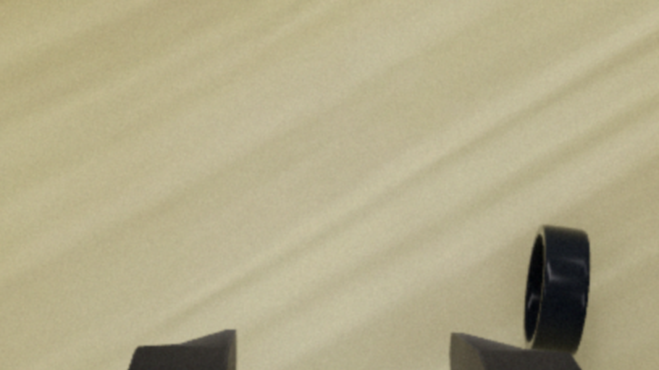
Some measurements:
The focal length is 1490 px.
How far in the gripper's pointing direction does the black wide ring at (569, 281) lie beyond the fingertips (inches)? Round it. 1 in
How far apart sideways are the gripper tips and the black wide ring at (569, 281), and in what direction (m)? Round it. 0.04 m right
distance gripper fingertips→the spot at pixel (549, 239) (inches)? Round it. 2 in
